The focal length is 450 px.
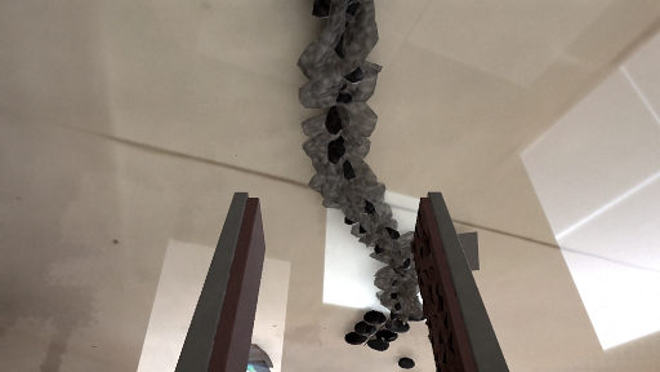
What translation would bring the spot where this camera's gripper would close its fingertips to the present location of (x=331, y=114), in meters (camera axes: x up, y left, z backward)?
(0.035, 0.001, -0.032)

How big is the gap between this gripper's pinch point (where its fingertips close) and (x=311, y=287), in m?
0.18

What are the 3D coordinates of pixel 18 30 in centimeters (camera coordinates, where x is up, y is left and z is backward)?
(4.8, 9.7, -13.9)

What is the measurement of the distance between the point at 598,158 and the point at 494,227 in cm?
6.2

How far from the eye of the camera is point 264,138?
17.9 centimetres

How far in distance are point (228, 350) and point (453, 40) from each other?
0.11m

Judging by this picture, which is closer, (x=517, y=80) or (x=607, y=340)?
(x=517, y=80)

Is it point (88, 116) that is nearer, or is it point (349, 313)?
point (88, 116)

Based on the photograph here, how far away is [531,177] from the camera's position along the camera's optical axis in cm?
19.8

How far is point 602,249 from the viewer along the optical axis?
25.1 centimetres

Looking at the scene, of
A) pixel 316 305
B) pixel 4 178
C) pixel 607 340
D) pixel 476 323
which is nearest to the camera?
pixel 476 323

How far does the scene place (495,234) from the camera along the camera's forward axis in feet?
0.78

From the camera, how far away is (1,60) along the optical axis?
0.15 m

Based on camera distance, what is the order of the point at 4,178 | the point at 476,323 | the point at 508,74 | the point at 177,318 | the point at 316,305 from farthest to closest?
the point at 177,318
the point at 316,305
the point at 4,178
the point at 508,74
the point at 476,323

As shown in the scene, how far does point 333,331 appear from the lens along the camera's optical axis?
1.175ft

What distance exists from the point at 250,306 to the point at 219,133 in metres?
0.09

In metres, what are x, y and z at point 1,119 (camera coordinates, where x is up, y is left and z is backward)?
(0.025, 0.125, -0.170)

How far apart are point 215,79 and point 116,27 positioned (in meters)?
0.03

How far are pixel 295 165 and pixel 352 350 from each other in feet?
0.85

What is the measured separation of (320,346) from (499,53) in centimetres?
31.1

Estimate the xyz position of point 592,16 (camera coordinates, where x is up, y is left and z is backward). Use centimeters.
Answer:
(5.1, -7.9, -13.5)

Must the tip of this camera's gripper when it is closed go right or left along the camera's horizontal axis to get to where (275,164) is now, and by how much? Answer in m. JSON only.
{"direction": "left", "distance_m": 0.026}

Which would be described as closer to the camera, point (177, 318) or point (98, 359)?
point (177, 318)

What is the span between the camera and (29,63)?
0.491ft

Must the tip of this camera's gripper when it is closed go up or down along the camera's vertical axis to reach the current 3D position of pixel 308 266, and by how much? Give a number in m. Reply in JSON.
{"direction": "down", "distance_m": 0.038}

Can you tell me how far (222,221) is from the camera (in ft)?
0.75

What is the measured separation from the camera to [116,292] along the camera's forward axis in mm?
298
